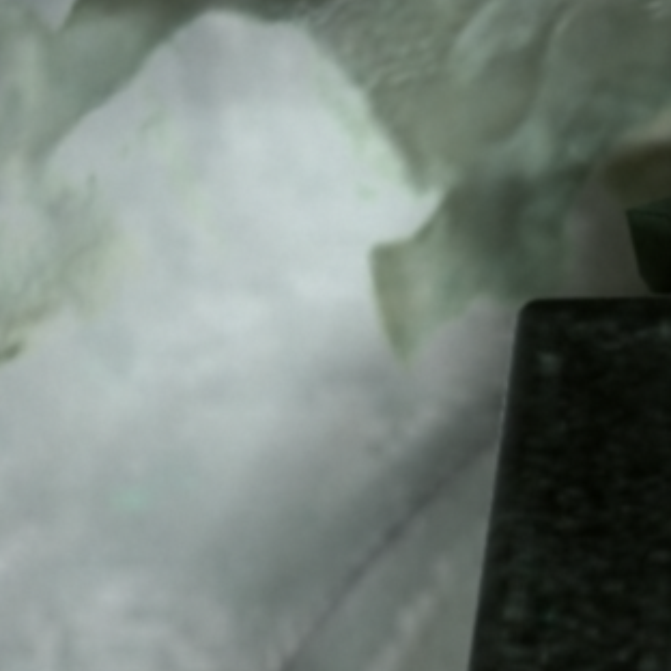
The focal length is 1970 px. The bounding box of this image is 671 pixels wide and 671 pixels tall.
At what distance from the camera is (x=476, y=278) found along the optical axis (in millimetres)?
228

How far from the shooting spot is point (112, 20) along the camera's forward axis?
18.4 centimetres

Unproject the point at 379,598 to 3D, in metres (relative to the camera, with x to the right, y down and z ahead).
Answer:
(0.005, 0.030, 0.223)

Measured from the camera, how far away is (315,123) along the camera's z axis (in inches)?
8.10

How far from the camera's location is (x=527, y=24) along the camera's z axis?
0.21 m

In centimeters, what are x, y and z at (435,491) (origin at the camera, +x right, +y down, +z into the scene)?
(1.2, 1.8, 23.2)

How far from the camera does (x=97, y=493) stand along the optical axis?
0.20 m

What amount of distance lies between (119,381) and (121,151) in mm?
25

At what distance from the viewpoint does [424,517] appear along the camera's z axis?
22.9 centimetres

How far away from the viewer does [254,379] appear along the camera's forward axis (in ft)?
0.70

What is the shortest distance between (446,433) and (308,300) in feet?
0.09

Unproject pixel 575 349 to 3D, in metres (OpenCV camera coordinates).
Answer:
(0.022, 0.001, 0.179)

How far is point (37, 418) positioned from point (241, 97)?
0.124ft

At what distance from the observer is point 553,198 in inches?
9.02

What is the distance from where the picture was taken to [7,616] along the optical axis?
195 millimetres
